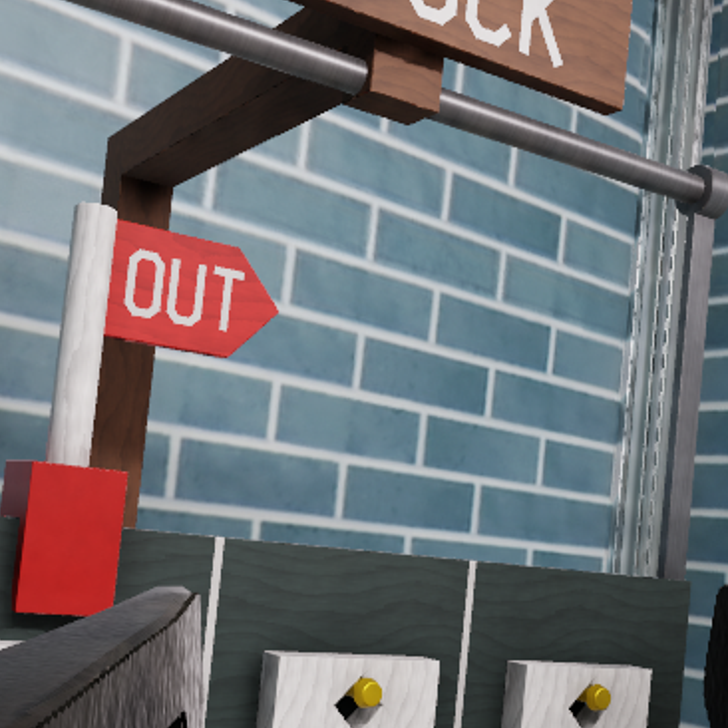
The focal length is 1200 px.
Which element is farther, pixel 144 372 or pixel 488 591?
pixel 144 372

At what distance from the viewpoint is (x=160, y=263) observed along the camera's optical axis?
31.4 centimetres

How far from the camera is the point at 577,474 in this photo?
35.37 inches

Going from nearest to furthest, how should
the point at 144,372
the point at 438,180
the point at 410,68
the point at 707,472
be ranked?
the point at 410,68
the point at 144,372
the point at 438,180
the point at 707,472

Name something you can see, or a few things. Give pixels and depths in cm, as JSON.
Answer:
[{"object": "red sign", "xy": [142, 273], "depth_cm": 31.1}]

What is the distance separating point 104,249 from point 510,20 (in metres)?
0.14

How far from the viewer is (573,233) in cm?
90.2

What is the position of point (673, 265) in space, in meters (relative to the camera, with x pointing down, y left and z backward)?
(-0.075, -0.238, -0.934)

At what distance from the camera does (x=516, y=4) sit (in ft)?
1.19

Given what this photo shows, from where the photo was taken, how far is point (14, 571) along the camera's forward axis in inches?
11.10

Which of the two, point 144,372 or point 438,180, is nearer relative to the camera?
point 144,372

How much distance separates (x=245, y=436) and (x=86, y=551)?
403 millimetres

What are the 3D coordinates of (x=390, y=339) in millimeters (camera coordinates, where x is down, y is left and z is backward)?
(-16, -17, -772)

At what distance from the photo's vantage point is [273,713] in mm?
307

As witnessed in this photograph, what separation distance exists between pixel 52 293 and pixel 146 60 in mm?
140

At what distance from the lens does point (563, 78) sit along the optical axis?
372 mm

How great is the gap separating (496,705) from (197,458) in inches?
13.44

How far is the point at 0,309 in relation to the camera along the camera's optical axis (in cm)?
59.5
